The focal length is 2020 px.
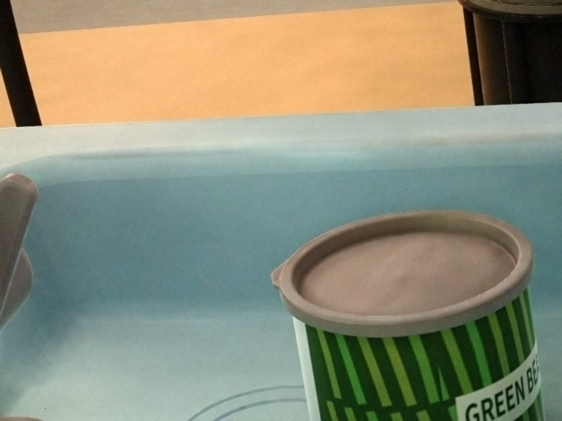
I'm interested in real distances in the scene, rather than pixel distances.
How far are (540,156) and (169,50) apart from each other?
0.564m

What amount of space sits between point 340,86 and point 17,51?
19.4 cm

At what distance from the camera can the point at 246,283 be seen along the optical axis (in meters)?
0.631

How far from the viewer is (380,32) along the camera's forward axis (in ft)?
3.616

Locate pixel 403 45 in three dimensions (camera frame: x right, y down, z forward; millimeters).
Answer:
(65, -88, 1077)

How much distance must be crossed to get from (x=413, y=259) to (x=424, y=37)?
566 mm

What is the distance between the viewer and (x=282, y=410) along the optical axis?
58.0cm

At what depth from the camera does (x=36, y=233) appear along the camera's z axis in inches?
25.01

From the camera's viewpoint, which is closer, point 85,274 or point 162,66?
point 85,274

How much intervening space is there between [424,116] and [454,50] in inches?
17.56

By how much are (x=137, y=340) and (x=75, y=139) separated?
0.068 meters

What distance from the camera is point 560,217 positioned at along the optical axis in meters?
0.593

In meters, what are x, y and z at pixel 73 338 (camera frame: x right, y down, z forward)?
(-0.066, 0.041, 0.639)

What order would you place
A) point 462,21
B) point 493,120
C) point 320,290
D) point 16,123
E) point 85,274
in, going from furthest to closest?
point 462,21 > point 16,123 > point 85,274 > point 493,120 > point 320,290

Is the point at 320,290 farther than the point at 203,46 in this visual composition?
No

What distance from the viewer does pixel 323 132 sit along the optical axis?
61.8cm

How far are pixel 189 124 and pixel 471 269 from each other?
151 mm

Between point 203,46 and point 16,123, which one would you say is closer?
point 16,123

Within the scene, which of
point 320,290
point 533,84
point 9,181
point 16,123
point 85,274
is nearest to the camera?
point 9,181

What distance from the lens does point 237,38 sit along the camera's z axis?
113.1 cm

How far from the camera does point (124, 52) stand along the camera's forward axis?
3.736ft

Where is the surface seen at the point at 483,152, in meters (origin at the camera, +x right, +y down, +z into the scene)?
(0.059, -0.017, 0.593)

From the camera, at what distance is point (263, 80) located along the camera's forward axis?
1.060 metres
